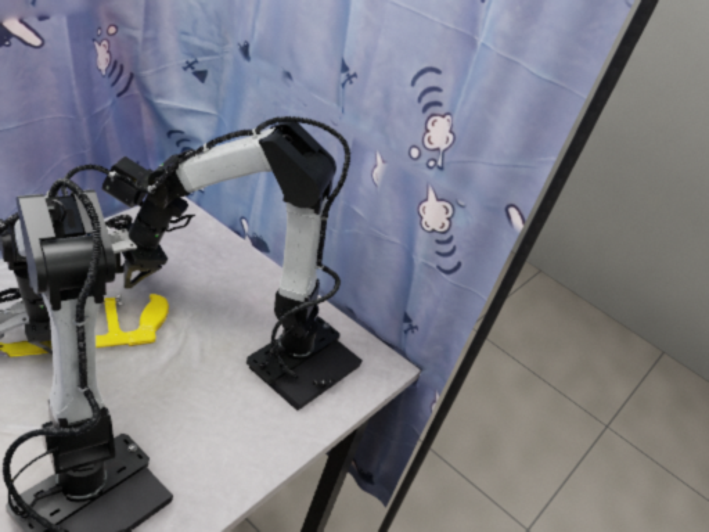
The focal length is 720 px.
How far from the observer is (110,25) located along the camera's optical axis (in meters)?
1.396

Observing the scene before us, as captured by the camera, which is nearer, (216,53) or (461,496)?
(216,53)

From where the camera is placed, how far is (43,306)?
115.6 centimetres

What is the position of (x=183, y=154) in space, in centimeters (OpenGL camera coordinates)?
(-29.2, 19.0, -123.5)

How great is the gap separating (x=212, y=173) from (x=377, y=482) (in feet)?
2.820

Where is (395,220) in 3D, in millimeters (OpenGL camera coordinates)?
(75, 83, -1337)

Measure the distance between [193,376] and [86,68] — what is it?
60.5 centimetres

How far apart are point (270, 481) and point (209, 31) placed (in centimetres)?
88.7

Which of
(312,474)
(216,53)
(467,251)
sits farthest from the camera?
(312,474)

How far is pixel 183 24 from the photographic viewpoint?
146.6 cm

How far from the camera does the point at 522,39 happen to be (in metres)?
1.068

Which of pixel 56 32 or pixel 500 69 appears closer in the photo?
pixel 500 69

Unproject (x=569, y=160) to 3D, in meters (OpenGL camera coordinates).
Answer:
(0.330, 0.162, -1.109)

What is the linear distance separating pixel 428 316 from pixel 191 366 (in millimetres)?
447

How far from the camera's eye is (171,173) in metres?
1.199

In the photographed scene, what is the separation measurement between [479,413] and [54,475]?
163.2cm

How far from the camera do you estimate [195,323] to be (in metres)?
1.401

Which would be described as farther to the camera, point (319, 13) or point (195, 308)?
point (195, 308)

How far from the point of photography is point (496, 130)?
1.148m

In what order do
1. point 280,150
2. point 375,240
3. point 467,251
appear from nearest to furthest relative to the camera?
point 280,150 → point 467,251 → point 375,240

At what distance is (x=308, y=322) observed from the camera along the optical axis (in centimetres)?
133.8

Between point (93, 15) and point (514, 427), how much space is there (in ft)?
5.905

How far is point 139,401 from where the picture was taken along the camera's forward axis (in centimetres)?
123.0
